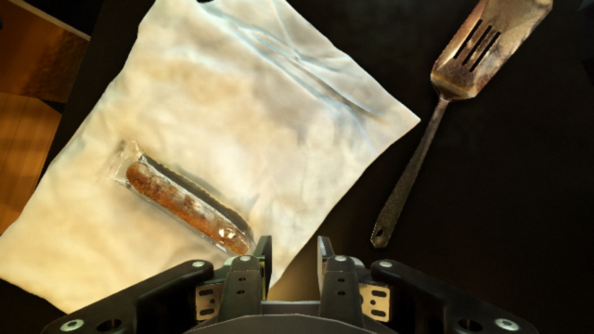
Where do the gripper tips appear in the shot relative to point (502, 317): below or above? above
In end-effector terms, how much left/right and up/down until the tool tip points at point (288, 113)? 1 cm left; 9 cm up
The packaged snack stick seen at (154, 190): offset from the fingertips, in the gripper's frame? 13 cm left; 2 cm up; 11 cm forward
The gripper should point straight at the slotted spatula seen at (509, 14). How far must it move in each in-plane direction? 19 cm right; 18 cm up
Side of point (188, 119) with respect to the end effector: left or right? left
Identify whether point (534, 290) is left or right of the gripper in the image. right
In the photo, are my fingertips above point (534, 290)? yes
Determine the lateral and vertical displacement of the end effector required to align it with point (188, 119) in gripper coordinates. 10 cm left; 9 cm up
